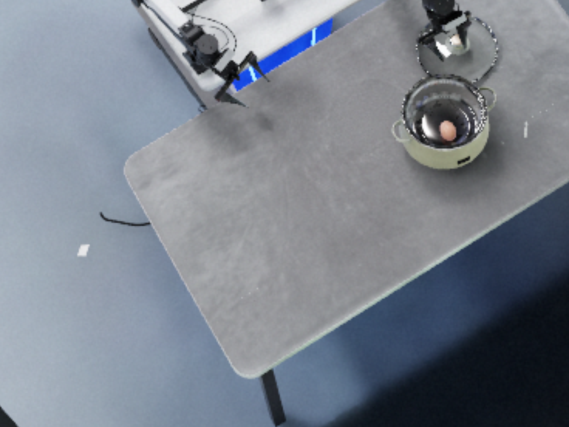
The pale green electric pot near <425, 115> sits 4.49 metres from the camera.
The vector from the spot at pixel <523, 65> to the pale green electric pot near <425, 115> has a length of 0.34 metres.
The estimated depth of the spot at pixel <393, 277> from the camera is 4.35 metres.
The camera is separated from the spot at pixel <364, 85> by 4.60 metres.
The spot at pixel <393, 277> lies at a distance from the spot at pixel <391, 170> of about 0.32 metres.
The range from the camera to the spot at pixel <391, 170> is 4.48 metres.
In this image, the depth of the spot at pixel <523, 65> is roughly 4.59 metres.
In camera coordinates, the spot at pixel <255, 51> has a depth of 4.67 metres.
